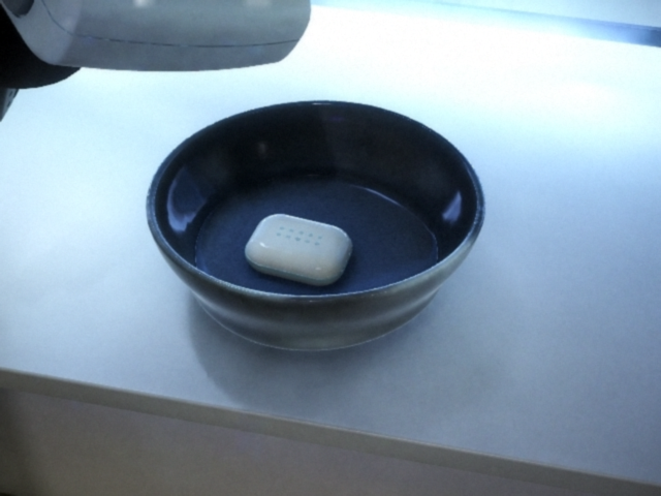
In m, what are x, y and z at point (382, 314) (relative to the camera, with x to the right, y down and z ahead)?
(0.026, 0.034, 0.395)

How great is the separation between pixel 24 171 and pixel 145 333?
18.3 cm

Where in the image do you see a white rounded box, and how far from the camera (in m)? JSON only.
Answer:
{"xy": [289, 247], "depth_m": 0.459}

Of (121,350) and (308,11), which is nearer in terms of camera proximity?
(308,11)

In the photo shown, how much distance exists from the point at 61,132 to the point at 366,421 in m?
0.333

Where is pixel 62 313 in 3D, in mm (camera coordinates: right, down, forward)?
(-154, 38, 451)

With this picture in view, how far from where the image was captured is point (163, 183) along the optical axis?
0.455 m

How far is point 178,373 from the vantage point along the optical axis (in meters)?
0.423

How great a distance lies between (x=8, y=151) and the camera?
0.565m

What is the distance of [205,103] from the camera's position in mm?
623

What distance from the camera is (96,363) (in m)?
0.425

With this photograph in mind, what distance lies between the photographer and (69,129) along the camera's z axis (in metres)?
0.588

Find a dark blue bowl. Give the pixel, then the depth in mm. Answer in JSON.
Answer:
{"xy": [354, 148], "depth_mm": 513}

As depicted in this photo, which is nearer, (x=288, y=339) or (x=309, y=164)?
(x=288, y=339)

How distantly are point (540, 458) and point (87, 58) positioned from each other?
0.321m

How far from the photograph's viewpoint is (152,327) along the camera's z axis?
44.6 centimetres

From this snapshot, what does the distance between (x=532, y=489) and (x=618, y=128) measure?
12.48 inches

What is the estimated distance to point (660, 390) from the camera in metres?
0.429

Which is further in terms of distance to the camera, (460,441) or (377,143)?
(377,143)
